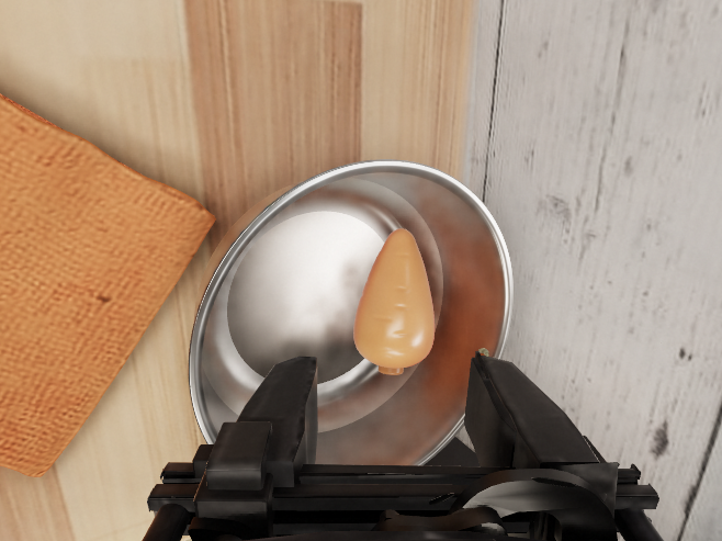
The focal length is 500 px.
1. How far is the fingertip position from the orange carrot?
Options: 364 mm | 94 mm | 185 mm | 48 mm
48 mm
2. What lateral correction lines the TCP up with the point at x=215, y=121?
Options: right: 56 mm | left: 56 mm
left: 56 mm
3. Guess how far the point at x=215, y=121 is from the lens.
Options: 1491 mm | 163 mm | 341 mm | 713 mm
163 mm
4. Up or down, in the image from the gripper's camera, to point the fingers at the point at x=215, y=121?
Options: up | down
up
